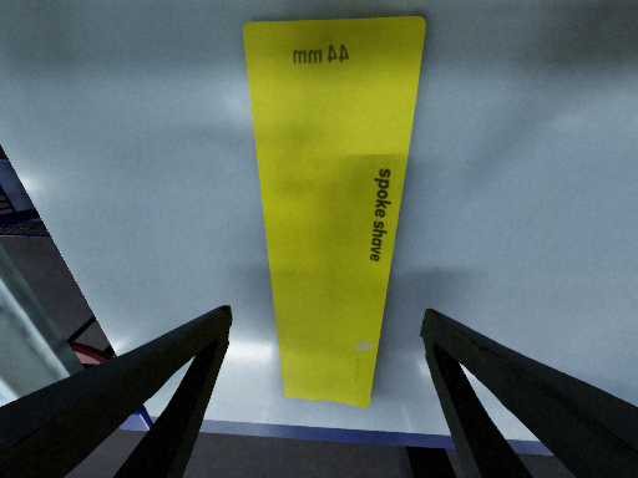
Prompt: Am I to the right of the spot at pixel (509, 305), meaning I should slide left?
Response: No

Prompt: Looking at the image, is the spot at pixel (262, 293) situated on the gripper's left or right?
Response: left

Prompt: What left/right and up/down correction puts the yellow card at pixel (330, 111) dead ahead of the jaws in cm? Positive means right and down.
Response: 0.2, -8.9

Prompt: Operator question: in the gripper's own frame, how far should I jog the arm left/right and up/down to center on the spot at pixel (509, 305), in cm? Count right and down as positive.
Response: 12.5, 2.3

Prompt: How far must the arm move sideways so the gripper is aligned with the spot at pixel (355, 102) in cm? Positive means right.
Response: 1.3

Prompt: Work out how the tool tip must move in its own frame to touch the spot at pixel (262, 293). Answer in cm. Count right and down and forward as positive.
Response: -4.3, 1.9, 4.0

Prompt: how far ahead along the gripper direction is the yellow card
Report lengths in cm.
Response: 3.9

